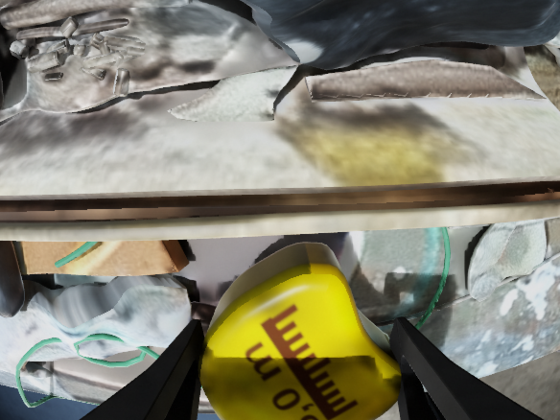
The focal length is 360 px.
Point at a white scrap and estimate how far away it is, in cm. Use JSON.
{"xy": [223, 97], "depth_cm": 12.3}
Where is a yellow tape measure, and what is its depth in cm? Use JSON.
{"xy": [327, 356], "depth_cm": 10.5}
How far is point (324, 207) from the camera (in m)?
0.105
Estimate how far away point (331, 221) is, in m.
0.101
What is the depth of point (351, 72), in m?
0.129
